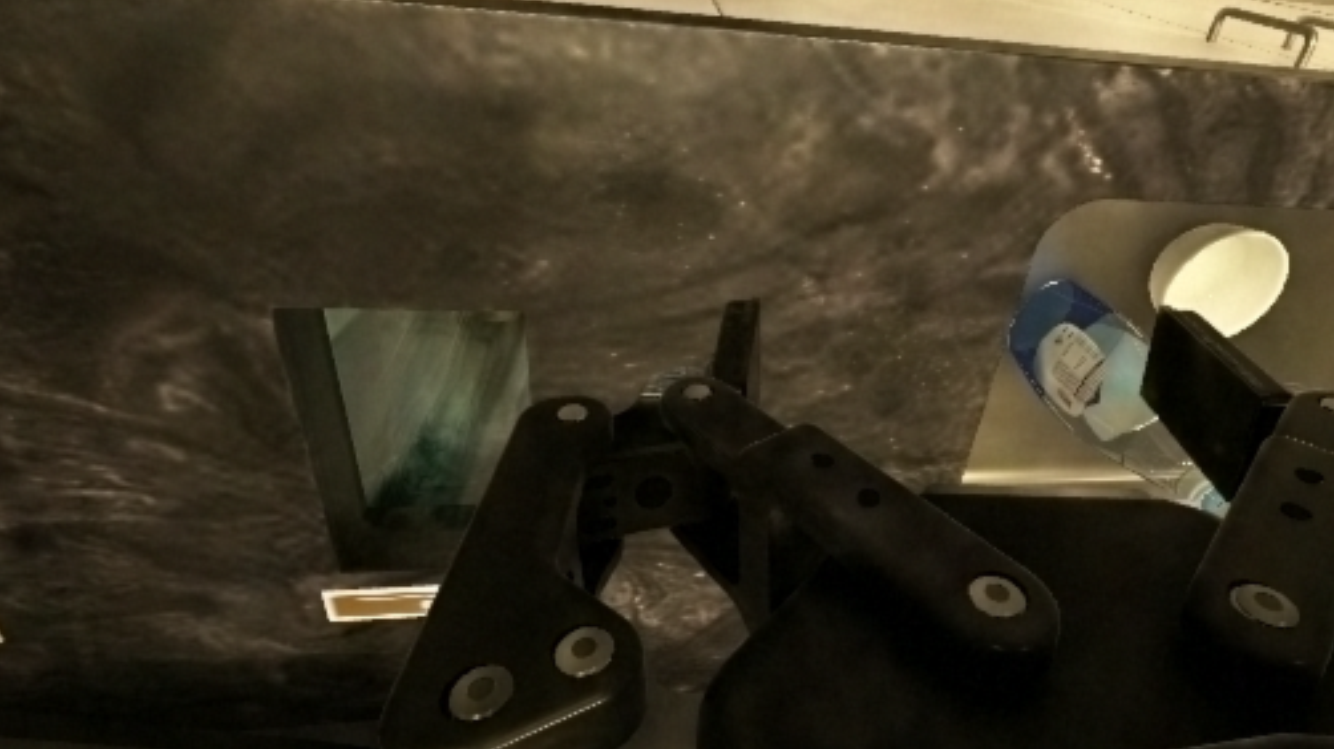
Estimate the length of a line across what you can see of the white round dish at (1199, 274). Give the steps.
Physical size ≈ 11.6 cm
Edges: (1160, 255), (1278, 295)
Size in the image = sqrt((1278 - 1160)^2 + (295 - 255)^2) = 125 px
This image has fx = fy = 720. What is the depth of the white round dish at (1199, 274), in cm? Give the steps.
Depth = focal length * physical size / size in the image = 720 * 11.6 / 125 = 66.8 cm
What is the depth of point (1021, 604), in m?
0.070
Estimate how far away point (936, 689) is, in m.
0.069
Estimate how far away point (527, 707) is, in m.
0.065
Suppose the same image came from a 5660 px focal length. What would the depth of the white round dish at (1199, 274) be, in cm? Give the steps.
Depth = focal length * physical size / size in the image = 5660 * 11.6 / 125 = 525.2 cm
